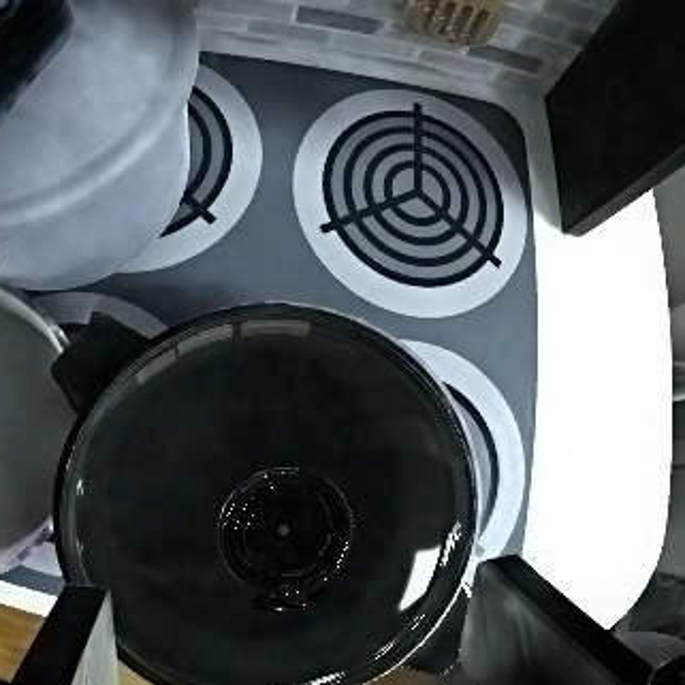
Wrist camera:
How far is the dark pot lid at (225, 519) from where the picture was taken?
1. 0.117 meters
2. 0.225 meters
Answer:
1
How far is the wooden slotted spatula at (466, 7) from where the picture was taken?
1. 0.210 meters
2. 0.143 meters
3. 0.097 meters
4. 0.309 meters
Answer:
1
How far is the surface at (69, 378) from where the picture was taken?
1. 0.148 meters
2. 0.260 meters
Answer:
1
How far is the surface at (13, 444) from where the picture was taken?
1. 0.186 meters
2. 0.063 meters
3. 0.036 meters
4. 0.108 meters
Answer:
1
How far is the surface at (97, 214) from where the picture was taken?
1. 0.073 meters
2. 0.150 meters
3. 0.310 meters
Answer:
2
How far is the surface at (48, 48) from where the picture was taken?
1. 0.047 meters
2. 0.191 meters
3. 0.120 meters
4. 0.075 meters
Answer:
3
